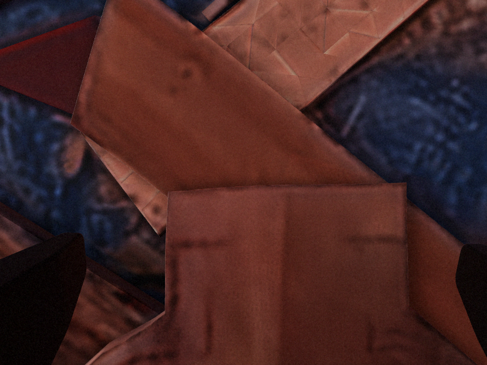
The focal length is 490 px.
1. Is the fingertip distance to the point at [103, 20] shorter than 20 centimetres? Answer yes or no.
Yes.
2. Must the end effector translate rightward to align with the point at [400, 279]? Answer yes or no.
Yes.
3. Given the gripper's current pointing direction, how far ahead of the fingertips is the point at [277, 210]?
Roughly 4.2 centimetres.
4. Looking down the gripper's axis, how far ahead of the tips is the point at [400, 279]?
Roughly 3.6 centimetres.
